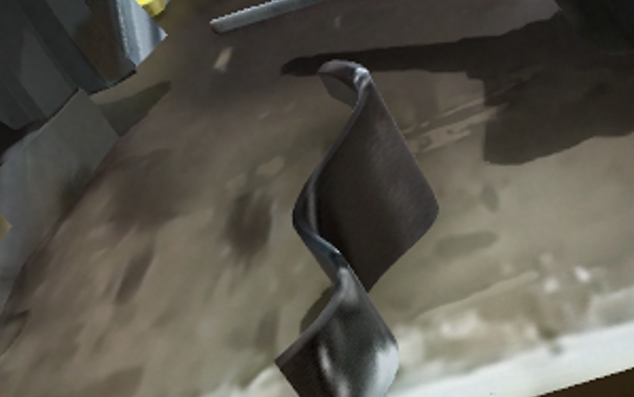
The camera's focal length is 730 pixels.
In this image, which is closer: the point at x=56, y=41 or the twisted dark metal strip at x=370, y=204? the twisted dark metal strip at x=370, y=204
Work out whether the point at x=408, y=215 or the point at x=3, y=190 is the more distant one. the point at x=3, y=190
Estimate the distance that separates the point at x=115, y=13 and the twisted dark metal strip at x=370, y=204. about 19 centimeters
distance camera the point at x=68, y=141 about 30 centimeters
